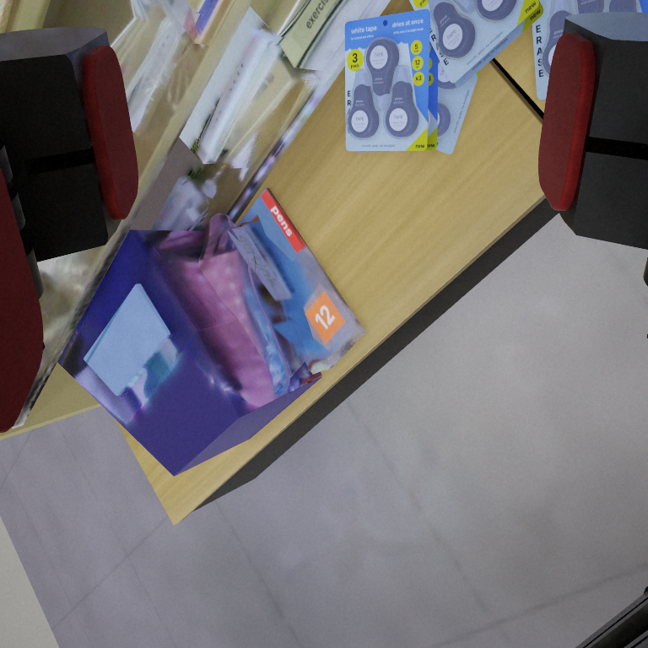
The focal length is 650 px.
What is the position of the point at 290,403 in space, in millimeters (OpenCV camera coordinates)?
(-57, 136, 1111)

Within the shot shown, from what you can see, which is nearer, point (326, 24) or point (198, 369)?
point (326, 24)

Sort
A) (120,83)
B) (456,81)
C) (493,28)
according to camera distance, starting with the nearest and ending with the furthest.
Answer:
(120,83) → (493,28) → (456,81)

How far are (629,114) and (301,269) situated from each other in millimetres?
906

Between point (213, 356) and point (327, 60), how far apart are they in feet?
1.446

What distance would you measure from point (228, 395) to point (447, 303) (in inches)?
16.19

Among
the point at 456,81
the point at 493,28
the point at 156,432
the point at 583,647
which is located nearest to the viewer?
the point at 493,28

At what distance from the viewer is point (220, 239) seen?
3.297 ft

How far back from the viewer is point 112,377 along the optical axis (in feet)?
3.542

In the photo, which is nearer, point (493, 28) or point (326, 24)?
point (493, 28)

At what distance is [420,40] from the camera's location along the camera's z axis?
784 millimetres

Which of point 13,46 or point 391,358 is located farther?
point 391,358

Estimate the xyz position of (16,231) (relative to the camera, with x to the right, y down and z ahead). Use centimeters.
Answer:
(-4.2, -1.3, 9.0)

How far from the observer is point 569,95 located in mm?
131

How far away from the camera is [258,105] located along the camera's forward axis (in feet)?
3.100

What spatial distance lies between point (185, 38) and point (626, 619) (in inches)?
33.65

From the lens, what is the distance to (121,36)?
2.426ft

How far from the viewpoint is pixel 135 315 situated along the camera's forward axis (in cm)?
99.7

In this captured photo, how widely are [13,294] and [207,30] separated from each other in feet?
2.366

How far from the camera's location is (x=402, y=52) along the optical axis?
2.634ft

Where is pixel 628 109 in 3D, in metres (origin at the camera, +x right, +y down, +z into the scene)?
(0.056, -0.040, 0.120)

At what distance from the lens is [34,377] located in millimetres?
92
